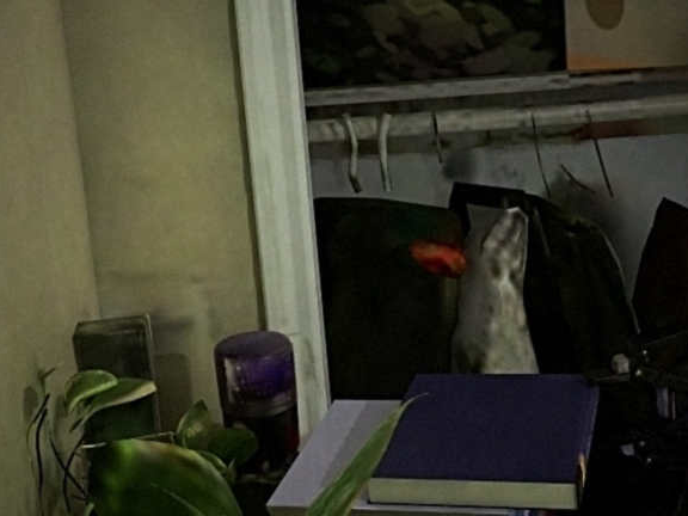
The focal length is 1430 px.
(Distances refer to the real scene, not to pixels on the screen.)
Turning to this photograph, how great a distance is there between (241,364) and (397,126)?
69.3cm

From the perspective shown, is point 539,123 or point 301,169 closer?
point 301,169

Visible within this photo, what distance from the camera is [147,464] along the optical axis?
0.67 metres

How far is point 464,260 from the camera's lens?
193.4 cm

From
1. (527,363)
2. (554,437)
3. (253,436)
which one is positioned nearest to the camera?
(554,437)

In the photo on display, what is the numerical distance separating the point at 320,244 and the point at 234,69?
471mm

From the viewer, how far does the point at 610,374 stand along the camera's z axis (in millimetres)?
1297

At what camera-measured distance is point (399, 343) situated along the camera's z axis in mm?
1995

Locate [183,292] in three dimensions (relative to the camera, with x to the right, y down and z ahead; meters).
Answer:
(-0.192, 0.041, 1.712)

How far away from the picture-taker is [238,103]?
5.430 feet

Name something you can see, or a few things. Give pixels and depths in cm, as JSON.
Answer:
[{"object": "green trailing plant", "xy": [167, 473], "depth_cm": 67.7}, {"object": "small purple jar", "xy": [247, 391], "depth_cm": 149.9}]

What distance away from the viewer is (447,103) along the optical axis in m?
2.40

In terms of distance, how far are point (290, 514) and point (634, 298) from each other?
3.794 ft

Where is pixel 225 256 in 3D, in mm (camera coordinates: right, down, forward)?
(-141, -2, 1703)

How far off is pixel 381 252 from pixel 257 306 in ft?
1.02

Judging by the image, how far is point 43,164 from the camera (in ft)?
4.61

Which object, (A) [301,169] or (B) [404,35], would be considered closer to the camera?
(A) [301,169]

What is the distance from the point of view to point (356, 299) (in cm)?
200.1
